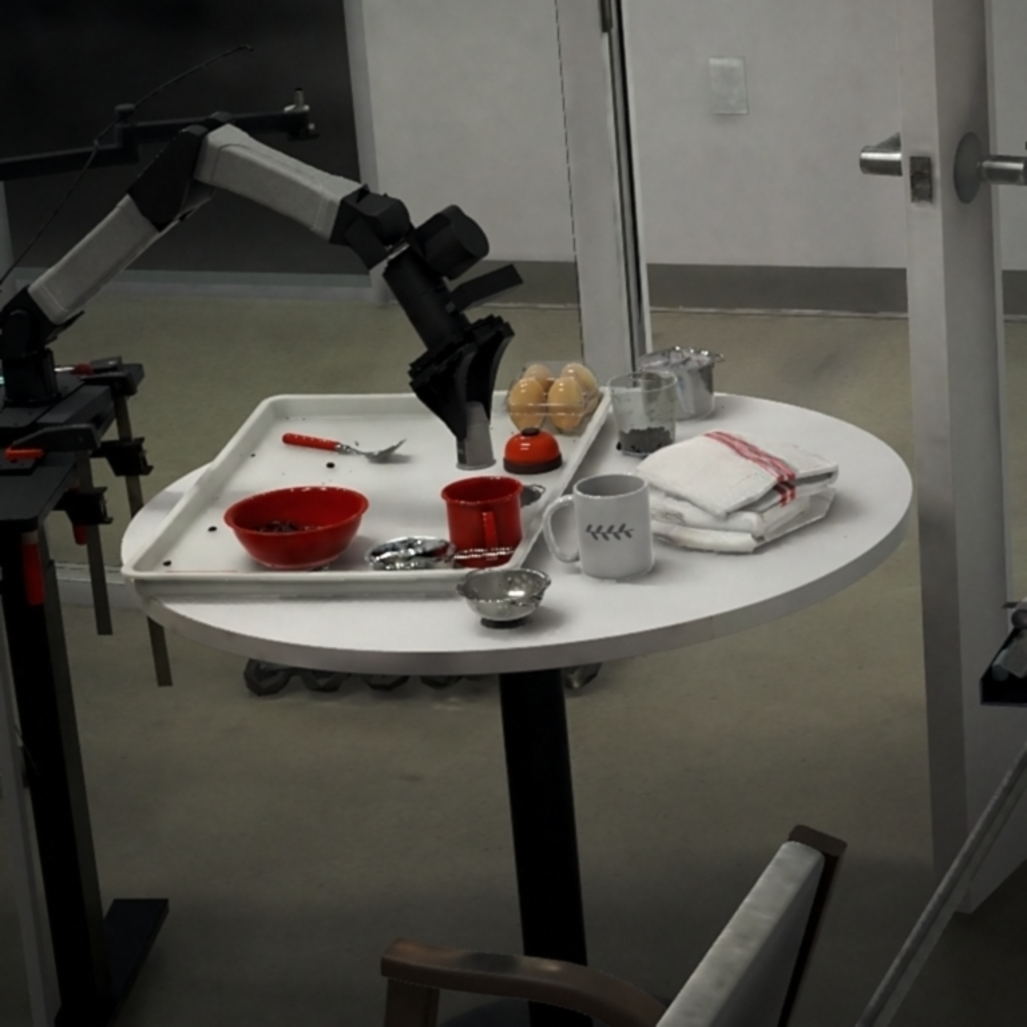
### Measured side to side, is the eggs @ column 544, row 396 larger than 0.2 meters?
No

### Where along the depth axis is the towel @ column 728, row 462, counting from the camera? Roughly is fine.
4.3 meters

### The red bowl is how far from the camera? Roughly is fine.
4.4 meters

